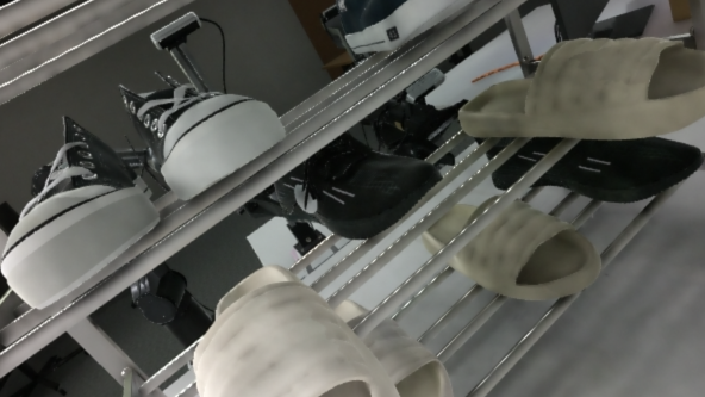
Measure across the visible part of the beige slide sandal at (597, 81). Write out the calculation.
Actual size ≈ 9.4 cm
Endpoints: (597, 38), (599, 139)
Size in the image = √((599 - 597)² + (139 - 38)²) = 101 px
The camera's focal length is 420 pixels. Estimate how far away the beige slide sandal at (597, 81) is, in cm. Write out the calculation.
Depth = focal length · actual size / size in the image = 420 · 9.4 / 101 = 39.1 cm
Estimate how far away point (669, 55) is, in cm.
37.8
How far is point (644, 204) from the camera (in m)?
0.572
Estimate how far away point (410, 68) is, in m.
0.310
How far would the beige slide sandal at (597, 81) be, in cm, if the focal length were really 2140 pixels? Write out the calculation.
Depth = focal length · actual size / size in the image = 2140 · 9.4 / 101 = 199.2 cm
